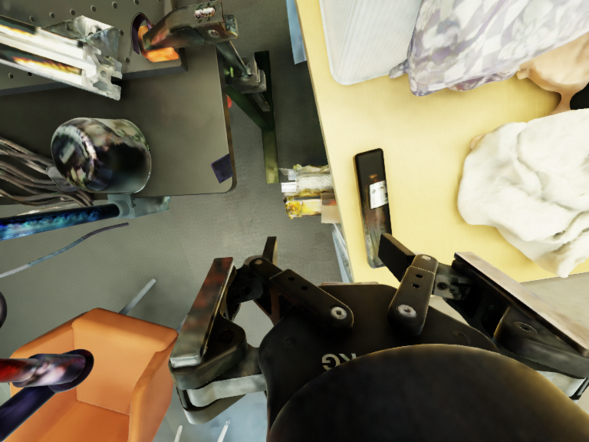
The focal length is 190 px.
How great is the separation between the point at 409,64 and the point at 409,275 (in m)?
0.256

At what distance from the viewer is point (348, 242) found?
0.356 m

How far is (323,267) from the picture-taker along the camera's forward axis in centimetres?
116.1

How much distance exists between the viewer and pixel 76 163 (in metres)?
0.198

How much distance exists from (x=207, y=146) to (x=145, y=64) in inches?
4.09

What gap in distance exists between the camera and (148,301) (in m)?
1.325

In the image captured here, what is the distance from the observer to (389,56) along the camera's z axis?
9.96 inches

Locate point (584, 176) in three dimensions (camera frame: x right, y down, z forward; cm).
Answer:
(36.5, -5.6, 24.0)

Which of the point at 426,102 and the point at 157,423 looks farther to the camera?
the point at 157,423

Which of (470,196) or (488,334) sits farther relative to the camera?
(470,196)

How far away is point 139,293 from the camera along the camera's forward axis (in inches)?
45.97

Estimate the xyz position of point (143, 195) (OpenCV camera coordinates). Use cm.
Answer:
(-21.0, -3.6, 26.4)

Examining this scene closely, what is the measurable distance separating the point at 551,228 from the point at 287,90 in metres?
1.044

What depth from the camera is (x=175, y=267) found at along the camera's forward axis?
1.247 meters

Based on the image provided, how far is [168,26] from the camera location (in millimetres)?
180

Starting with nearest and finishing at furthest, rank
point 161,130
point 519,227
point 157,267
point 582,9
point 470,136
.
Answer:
point 582,9, point 161,130, point 519,227, point 470,136, point 157,267

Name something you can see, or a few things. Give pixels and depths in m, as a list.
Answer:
- long black box (371, 162): 0.296 m
- shiny metallic cup (107, 155): 0.204 m

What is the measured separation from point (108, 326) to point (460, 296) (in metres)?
1.285
